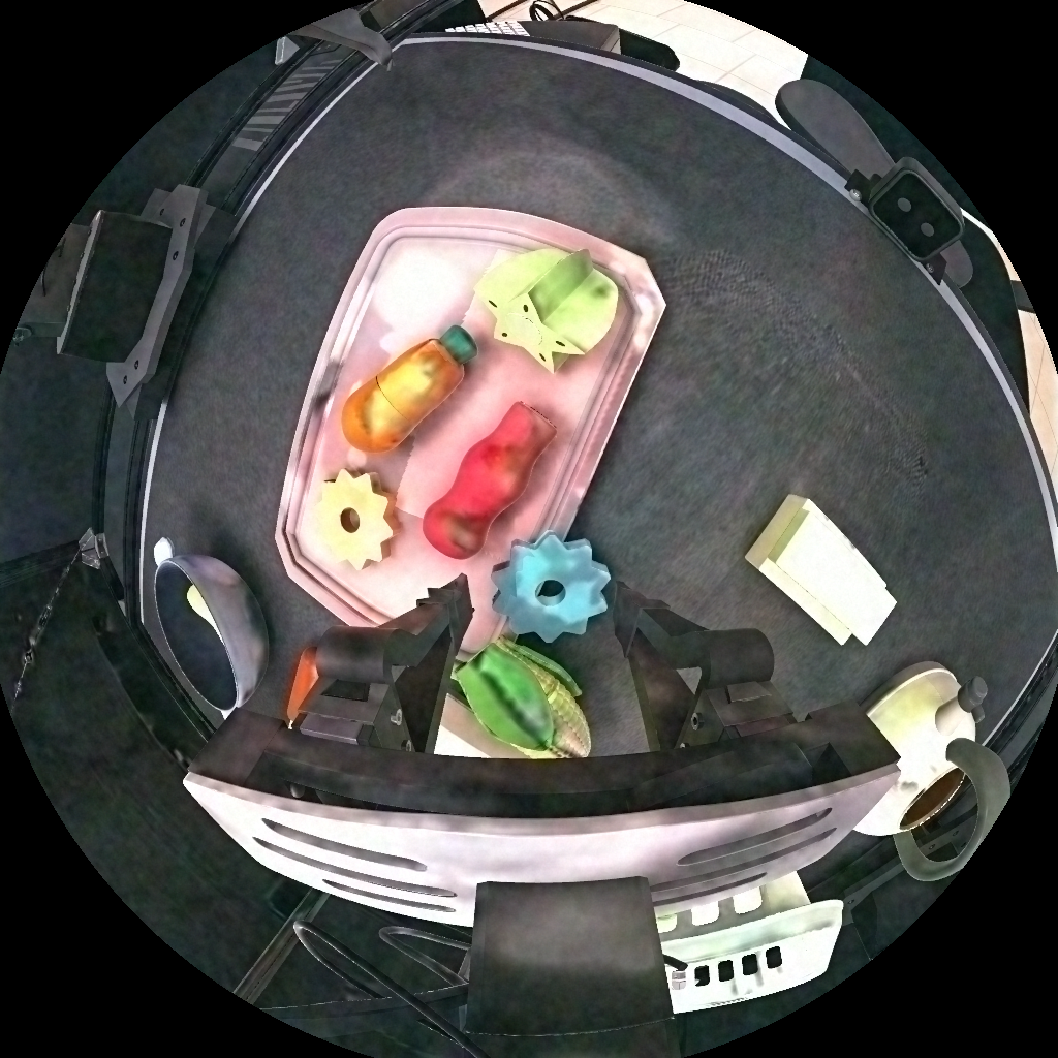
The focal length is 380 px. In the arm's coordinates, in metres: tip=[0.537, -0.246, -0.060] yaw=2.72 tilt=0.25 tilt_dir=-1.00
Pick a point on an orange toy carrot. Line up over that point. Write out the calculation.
Orange toy carrot: pixel (400, 409)
Going straight down, the gripper lands at: (551, 577)
Error right in the picture: about -0.057 m
Error up in the picture: about 0.076 m
Picture right, in the arm's axes = (cos(yaw), sin(yaw)) = (cos(2.72), sin(2.72)) = (-0.912, 0.409)
Picture up, in the arm's axes = (-sin(yaw), cos(yaw)) = (-0.409, -0.912)
Move = error right * picture right + error up * picture up = -0.057 * (-0.912, 0.409) + 0.076 * (-0.409, -0.912) = (0.021, -0.093) m
Target = tip + move = (0.537, -0.246) + (0.021, -0.093) = (0.558, -0.339) m
Distance to move = sqrt(0.021^2 + (-0.093)^2) = 0.095 m
Already lined up (within 0.02 m)? 0.095 >= 0.02, so no
